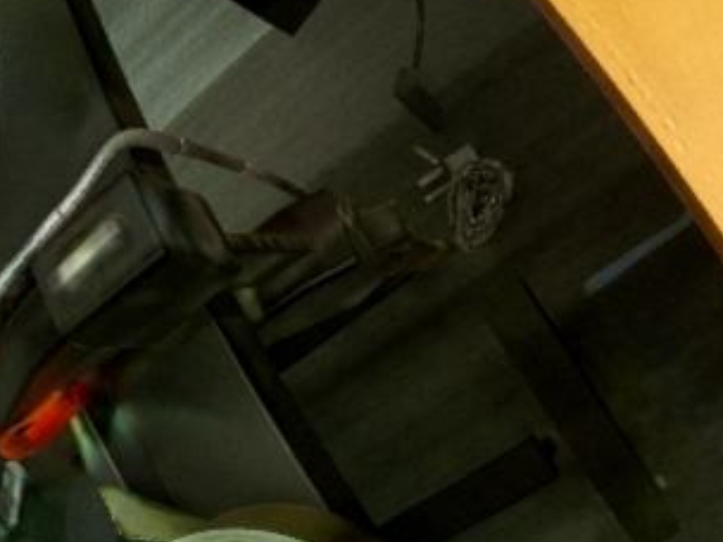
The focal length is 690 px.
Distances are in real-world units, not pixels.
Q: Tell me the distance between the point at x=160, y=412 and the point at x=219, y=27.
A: 1.108 m
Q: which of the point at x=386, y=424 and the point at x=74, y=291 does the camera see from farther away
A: the point at x=386, y=424
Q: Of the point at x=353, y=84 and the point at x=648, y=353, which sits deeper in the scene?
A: the point at x=353, y=84
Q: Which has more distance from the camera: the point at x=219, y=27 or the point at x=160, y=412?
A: the point at x=219, y=27
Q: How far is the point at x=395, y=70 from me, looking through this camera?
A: 1.041 m
